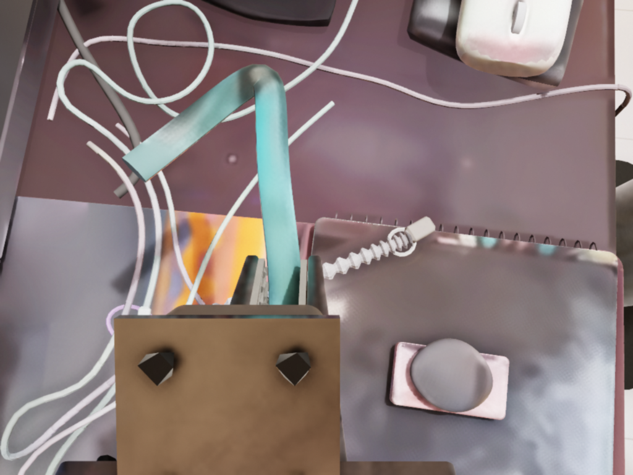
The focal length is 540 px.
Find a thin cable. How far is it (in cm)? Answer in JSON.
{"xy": [214, 243], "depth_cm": 31.7}
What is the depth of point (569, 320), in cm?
30.4
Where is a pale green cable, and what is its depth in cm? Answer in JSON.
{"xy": [130, 41], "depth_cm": 33.9}
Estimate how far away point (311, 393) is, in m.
0.064
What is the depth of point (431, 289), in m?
0.308
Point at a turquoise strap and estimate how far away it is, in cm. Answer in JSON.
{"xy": [286, 256], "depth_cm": 17.8}
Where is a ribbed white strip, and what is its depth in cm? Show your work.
Pixel: (420, 231)
Edge pixels: (326, 278), (435, 226)
Apparent size = √((435 − 326)² + (278 − 226)²) = 121 px
Physical size ≈ 6.9 cm
Depth = focal length × physical size / apparent size = 540 × 6.9 / 121 = 30.8 cm
